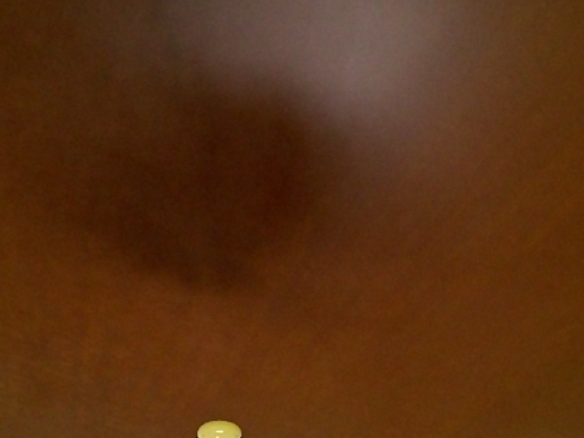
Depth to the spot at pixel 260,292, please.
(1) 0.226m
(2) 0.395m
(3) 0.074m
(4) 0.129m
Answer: 4
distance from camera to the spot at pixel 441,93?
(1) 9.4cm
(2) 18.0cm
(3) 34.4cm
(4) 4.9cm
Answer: 1
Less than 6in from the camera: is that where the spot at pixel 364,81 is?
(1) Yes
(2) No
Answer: 1
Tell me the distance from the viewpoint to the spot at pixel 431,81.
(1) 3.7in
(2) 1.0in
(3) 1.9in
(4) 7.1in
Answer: 1
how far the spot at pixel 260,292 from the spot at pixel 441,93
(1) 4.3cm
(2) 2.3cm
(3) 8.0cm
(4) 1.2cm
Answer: 3
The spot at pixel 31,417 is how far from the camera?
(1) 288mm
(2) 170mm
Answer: 2
